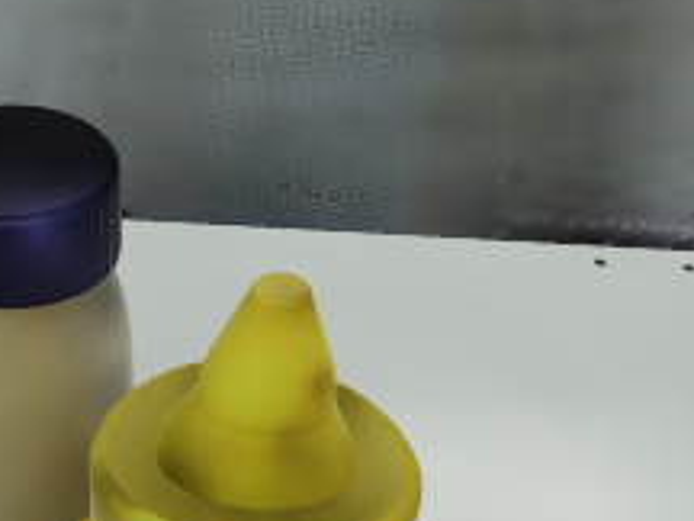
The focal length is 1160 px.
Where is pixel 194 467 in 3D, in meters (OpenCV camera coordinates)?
(-0.018, 0.024, 0.131)

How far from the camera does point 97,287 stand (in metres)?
0.184

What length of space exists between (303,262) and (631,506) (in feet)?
0.490

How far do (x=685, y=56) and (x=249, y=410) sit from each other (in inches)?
21.96

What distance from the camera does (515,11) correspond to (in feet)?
2.054

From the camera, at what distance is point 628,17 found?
2.066 ft

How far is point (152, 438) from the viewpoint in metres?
0.138

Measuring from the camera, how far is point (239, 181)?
2.206 ft

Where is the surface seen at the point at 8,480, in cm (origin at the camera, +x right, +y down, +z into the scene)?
(-5.7, 3.7, 18.9)

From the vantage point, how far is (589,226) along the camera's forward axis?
0.692 m

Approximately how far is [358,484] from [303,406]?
0.015 metres

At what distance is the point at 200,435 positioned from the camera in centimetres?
13.1

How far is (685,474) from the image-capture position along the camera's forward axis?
1.236ft

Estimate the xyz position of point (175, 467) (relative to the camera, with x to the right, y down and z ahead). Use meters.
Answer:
(-0.020, 0.024, 0.132)

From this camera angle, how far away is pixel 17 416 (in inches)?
7.17
